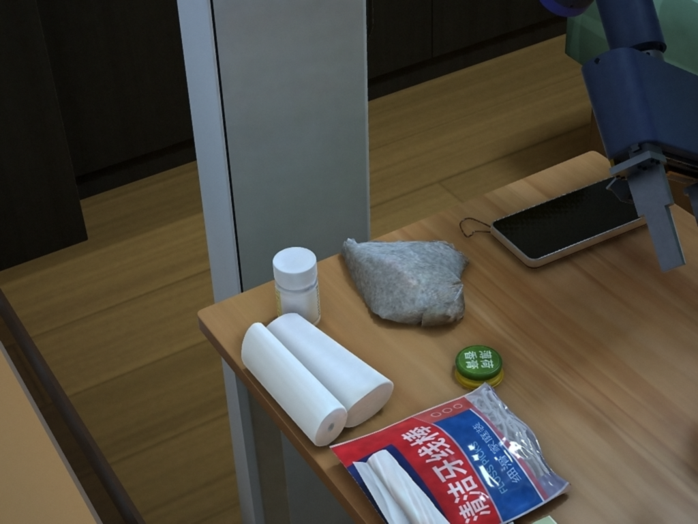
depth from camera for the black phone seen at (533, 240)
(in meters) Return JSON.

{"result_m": 1.15}

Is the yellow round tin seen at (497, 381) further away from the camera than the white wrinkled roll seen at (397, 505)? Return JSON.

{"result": true}

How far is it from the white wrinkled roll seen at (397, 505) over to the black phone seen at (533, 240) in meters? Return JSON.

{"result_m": 0.37}

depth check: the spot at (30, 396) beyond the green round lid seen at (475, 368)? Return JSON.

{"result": true}

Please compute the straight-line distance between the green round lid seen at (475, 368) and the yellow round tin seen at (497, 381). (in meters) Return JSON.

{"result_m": 0.02}

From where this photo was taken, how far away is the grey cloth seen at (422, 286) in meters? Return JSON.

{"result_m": 1.07}

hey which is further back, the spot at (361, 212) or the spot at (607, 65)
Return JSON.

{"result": "spot at (361, 212)"}

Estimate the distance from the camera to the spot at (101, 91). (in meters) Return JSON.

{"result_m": 2.45}

